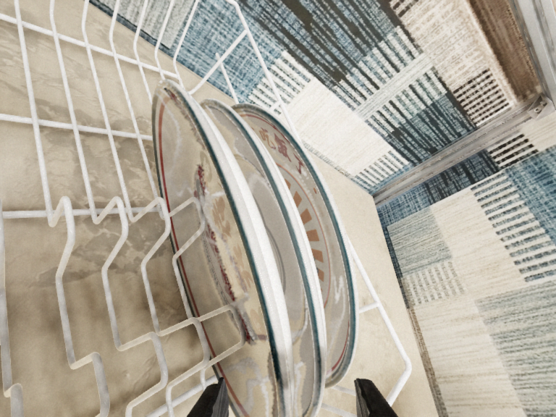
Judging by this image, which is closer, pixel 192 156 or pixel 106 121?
pixel 192 156

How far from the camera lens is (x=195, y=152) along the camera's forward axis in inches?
6.79

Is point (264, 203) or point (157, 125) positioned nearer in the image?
point (264, 203)

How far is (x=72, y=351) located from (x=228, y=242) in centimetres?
10.9

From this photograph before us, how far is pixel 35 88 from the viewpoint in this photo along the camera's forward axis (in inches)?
9.76

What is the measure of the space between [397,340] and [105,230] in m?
0.261

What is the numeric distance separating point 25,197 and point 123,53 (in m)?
0.229

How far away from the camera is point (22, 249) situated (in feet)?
0.621

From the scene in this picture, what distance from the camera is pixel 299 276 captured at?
141 mm

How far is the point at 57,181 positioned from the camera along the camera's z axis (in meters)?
0.224

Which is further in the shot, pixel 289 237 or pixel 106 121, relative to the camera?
pixel 106 121

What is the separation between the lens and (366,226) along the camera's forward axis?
571 mm

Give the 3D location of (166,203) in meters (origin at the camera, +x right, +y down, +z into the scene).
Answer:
(-0.096, -0.005, 0.238)

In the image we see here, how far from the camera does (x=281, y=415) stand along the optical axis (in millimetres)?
88

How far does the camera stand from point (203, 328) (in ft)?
0.752

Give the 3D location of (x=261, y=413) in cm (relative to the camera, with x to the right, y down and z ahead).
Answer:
(-0.9, 10.7, 14.4)

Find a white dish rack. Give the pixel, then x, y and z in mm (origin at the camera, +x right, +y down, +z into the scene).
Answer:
(93, 356), at (-81, 65, 121)

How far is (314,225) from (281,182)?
0.069m
